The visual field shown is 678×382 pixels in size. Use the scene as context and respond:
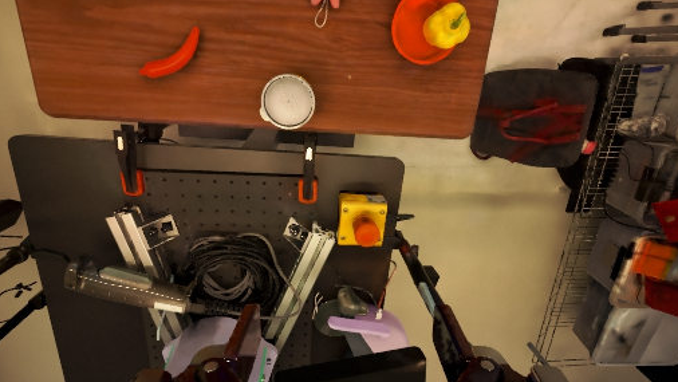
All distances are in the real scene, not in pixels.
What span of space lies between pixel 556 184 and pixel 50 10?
1.609 meters

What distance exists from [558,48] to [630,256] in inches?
30.27

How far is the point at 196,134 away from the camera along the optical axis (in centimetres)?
117.6

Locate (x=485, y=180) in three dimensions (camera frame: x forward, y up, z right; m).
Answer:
(1.368, 0.044, 0.595)

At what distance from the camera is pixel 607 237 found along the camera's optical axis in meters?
1.267

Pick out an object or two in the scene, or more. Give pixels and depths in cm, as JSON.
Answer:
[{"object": "coiled black cable", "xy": [260, 255], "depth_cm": 56.9}, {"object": "clamp", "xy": [311, 196], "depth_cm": 54.2}, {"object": "orange toy chili", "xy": [189, 47], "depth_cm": 42.1}]

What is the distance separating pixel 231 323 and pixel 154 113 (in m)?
0.341

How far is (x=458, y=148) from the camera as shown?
1312mm

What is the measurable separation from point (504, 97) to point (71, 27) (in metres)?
1.141

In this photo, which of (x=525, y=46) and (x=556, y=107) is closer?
(x=556, y=107)

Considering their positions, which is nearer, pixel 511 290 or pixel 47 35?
pixel 47 35

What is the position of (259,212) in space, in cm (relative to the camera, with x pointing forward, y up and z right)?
(55.8, -3.5, -13.1)

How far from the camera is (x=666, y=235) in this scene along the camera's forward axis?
3.603 feet

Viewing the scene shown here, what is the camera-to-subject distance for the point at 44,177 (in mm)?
520

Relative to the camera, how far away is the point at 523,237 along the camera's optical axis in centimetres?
147.7

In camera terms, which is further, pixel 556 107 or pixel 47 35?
pixel 556 107

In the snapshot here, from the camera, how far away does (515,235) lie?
146.9cm

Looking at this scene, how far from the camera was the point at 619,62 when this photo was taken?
113.1 centimetres
